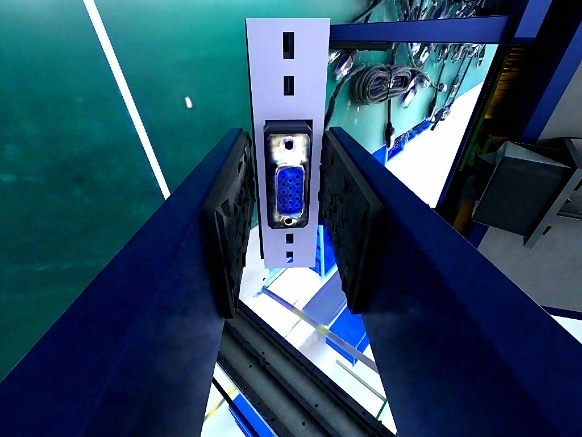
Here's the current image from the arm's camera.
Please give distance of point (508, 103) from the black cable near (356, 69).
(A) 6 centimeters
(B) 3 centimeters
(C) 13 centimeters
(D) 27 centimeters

C

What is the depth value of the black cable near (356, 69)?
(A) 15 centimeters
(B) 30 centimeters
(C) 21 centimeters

C

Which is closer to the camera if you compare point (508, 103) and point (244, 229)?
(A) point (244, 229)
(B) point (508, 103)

A

